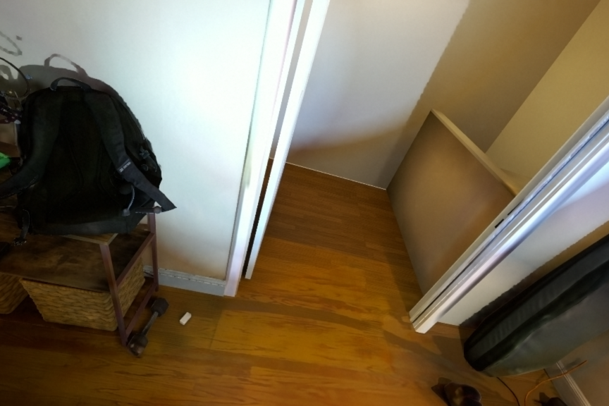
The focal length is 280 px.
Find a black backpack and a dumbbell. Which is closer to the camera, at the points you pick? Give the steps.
Black backpack: pixel (90, 153), depth ≈ 88.7 cm
Dumbbell: pixel (141, 341), depth ≈ 127.4 cm
Compare the depths: 88.7 < 127.4
Answer: black backpack
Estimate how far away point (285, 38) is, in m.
0.844
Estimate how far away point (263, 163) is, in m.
1.123
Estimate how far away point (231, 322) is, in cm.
154.0
